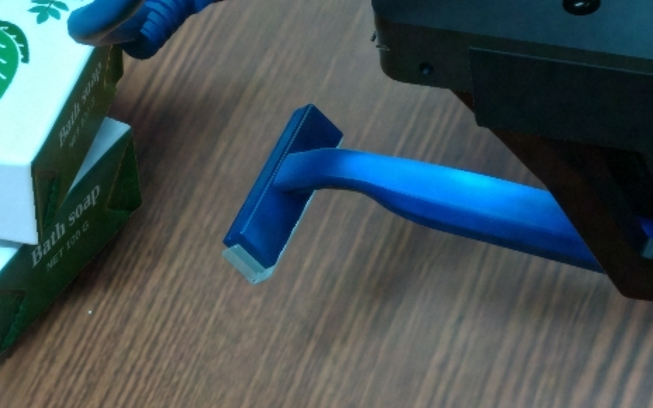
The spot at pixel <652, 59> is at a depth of 0.399 m.
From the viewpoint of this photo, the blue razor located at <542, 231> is 0.502 m away.
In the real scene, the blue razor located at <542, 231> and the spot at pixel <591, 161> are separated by 0.028 m, point to point.
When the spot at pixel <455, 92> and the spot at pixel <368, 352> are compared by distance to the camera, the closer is the spot at pixel <455, 92>.
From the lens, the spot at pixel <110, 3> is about 0.388 m away.
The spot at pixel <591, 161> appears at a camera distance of 0.478 m.
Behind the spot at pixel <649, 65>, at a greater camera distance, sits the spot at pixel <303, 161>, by 0.120 m.
